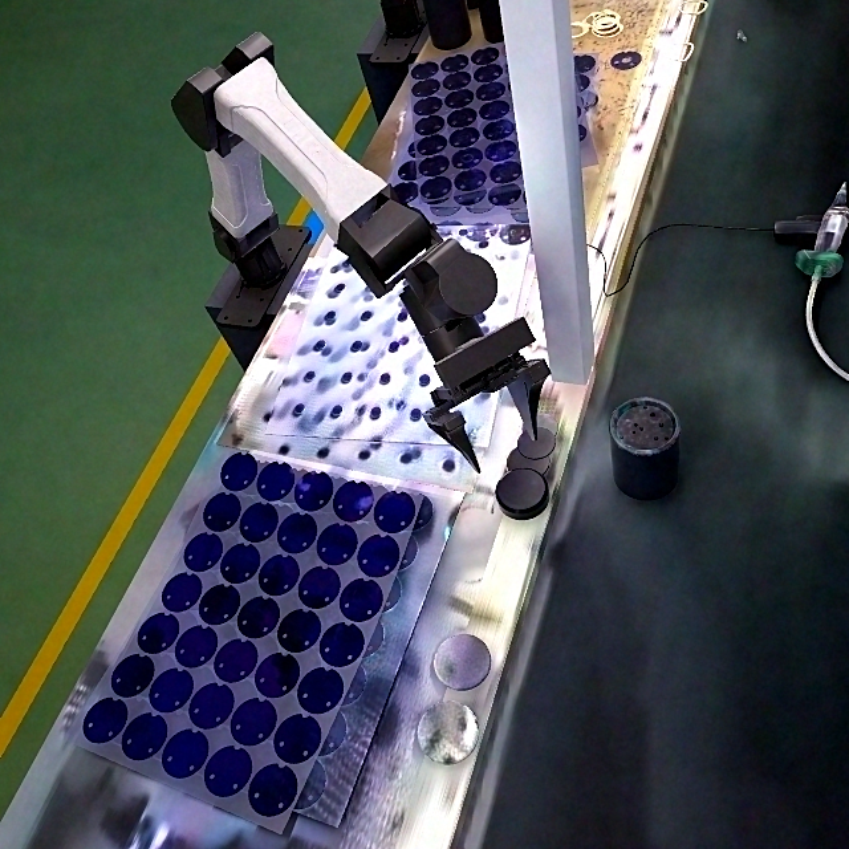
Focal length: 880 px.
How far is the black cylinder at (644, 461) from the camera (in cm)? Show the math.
True span ≈ 11.7 cm
Opposite edges: (644, 396), (644, 501)
Span in the image = 501 − 396 = 105 px
Distance = focal length × true span ÷ span in the image = 880 × 11.7 ÷ 105 = 98.1 cm
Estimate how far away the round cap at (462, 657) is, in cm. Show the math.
True span ≈ 5.7 cm
Opposite edges: (462, 634), (462, 691)
Span in the image = 691 − 634 = 57 px
Distance = focal length × true span ÷ span in the image = 880 × 5.7 ÷ 57 = 88.0 cm
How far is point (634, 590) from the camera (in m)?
0.906
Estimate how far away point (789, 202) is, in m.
1.169
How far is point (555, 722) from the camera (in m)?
0.848
